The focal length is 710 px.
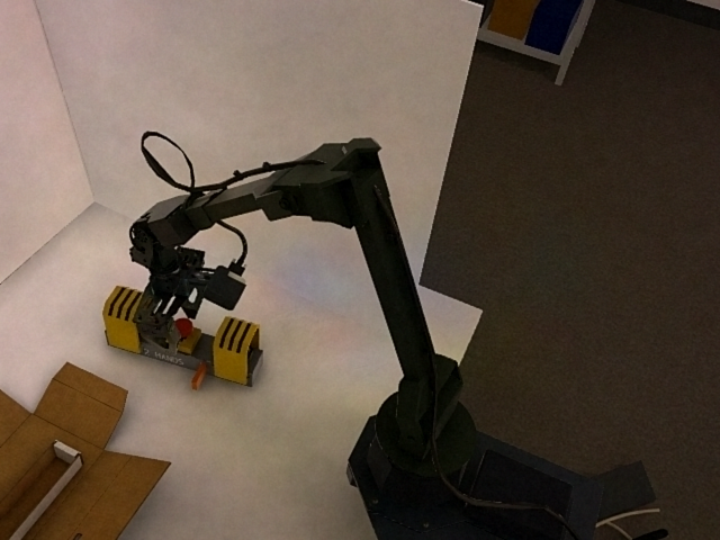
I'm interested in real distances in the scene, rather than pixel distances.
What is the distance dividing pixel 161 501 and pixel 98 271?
17.26 inches

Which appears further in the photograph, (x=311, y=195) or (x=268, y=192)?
(x=268, y=192)

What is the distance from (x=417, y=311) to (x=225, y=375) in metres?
0.440

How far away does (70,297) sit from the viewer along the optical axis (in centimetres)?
116.8

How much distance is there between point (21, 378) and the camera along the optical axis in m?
1.055

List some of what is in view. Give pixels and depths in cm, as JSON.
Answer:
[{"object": "hood", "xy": [236, 341], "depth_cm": 102.4}]

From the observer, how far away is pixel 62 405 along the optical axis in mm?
1014

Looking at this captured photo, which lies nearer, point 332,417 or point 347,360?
point 332,417

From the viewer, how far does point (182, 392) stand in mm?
1071

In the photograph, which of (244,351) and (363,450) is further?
(244,351)

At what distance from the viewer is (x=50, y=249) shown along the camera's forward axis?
1234 millimetres

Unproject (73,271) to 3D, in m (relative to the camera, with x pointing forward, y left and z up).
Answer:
(1.206, 0.483, -0.003)

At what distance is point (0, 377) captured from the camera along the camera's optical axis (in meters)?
1.053

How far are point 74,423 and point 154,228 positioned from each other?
347 millimetres

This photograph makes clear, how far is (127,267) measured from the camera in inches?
48.28

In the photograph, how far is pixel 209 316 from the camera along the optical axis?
1174 millimetres

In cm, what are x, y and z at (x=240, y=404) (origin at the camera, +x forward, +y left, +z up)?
(106.8, 17.9, -20.1)

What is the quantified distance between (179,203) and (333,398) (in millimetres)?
409
